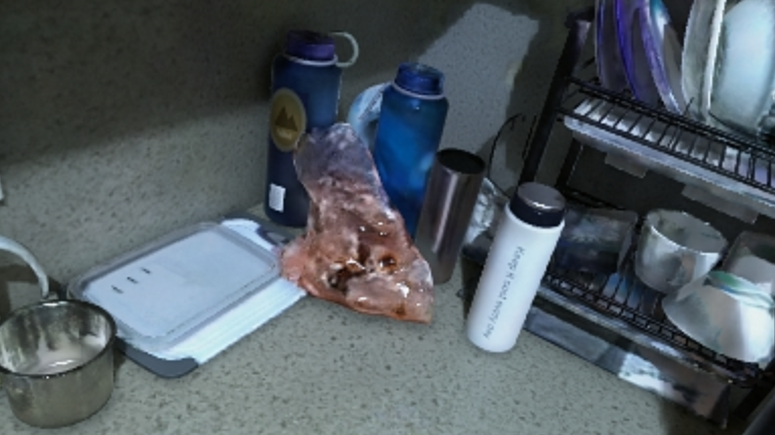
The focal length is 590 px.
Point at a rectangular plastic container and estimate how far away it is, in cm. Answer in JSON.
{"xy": [219, 257], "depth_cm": 79.8}
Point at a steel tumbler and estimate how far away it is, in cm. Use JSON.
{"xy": [444, 239], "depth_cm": 82.0}
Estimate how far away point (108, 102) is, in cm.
64.1
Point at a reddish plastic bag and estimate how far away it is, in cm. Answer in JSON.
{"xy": [361, 274], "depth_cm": 77.3}
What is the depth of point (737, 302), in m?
0.709
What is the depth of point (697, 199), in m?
0.948
